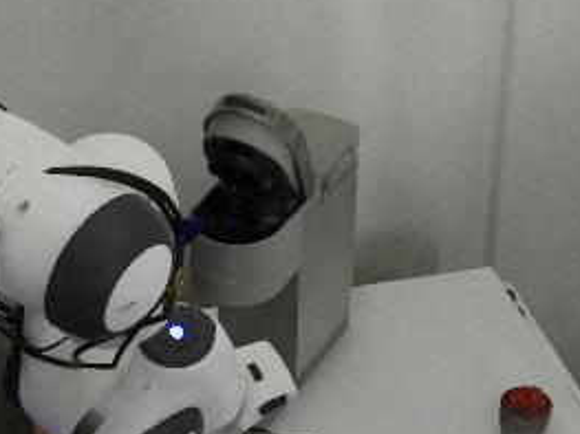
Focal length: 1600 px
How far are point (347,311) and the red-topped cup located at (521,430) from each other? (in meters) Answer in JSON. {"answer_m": 0.30}
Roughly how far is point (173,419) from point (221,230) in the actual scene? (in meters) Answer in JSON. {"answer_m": 0.42}
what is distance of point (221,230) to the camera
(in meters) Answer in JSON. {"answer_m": 1.79}
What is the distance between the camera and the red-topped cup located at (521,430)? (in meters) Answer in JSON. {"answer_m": 1.84}
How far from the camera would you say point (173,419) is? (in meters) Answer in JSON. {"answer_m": 1.40}
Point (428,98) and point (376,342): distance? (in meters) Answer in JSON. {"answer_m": 0.39}
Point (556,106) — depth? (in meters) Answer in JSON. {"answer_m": 2.30}
